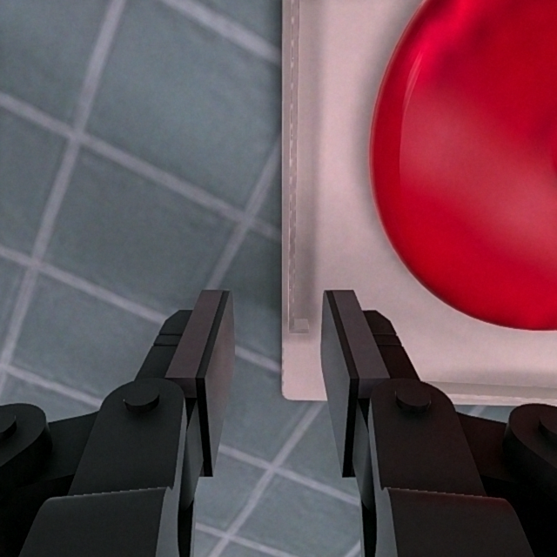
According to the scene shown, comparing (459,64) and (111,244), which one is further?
(111,244)

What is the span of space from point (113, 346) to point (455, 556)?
119mm

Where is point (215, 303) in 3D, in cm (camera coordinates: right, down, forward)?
(-1.4, 0.5, 9.7)

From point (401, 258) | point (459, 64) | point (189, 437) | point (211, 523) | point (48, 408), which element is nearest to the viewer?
point (189, 437)

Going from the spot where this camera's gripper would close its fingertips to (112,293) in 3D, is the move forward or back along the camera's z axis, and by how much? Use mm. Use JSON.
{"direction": "forward", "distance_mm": 26}

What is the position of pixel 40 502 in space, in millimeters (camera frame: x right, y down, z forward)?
(-32, 30, 60)

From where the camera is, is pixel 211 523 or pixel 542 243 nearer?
pixel 542 243

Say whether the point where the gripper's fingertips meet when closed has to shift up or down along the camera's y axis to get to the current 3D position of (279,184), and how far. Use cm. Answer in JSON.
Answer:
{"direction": "up", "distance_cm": 3.9}

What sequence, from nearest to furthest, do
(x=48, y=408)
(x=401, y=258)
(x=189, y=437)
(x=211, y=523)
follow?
(x=189, y=437), (x=401, y=258), (x=48, y=408), (x=211, y=523)

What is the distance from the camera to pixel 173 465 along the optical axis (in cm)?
5.5

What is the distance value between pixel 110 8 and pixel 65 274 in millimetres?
70

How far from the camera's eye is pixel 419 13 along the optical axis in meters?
0.091

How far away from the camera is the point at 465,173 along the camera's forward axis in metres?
0.100

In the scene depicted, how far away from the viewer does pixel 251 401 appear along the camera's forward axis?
14.6 centimetres

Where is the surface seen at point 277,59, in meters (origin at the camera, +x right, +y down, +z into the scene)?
(0.000, -0.052, 0.106)

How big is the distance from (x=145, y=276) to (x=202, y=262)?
0.67 inches

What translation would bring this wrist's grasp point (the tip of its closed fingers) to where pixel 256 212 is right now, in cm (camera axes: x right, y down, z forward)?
(-0.6, -3.2, 1.6)

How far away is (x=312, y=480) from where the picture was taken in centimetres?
16.0

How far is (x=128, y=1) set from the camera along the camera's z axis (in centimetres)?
10.1

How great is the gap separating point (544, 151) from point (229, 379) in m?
0.087

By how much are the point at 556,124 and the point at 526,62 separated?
15 mm

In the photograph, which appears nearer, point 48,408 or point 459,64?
point 459,64

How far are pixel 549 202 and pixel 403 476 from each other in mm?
80

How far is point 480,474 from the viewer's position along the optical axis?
0.197 ft

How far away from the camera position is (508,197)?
10.3 centimetres

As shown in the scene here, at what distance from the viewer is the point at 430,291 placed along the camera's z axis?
11.5 cm

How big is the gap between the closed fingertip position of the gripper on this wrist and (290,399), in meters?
0.048
